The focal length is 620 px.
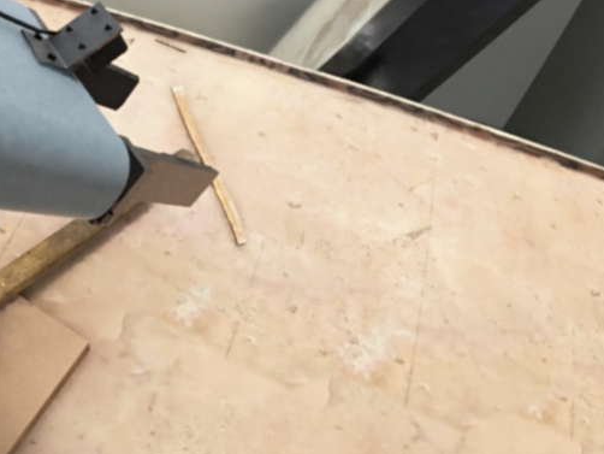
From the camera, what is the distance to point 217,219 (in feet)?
1.980

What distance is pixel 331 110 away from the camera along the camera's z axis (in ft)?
2.371

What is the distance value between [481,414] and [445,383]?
0.153 ft

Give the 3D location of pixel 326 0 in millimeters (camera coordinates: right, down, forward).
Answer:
(59, -508, 1334)

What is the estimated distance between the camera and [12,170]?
0.699ft

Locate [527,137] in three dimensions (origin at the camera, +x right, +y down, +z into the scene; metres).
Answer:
(0.583, -0.216, 1.518)

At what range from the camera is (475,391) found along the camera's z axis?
563mm

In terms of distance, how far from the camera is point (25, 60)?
255 millimetres

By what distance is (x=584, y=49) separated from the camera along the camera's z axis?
128.0cm

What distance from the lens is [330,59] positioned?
1.176 metres

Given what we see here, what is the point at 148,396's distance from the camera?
0.493 meters

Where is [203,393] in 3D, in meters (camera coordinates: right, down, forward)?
(-0.080, 0.141, 0.507)

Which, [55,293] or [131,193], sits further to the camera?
[55,293]

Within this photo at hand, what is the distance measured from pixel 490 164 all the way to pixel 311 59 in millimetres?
632

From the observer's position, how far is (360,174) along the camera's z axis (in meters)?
0.678

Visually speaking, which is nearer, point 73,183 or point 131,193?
point 73,183

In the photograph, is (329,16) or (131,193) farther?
(329,16)

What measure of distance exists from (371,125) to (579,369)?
1.196 feet

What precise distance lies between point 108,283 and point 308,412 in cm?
20.9

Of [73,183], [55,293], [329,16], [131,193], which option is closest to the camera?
[73,183]

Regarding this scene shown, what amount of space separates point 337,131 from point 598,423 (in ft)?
1.416

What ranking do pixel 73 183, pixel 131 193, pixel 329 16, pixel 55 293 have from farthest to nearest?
pixel 329 16, pixel 55 293, pixel 131 193, pixel 73 183

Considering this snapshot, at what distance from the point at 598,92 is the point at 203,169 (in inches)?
43.73
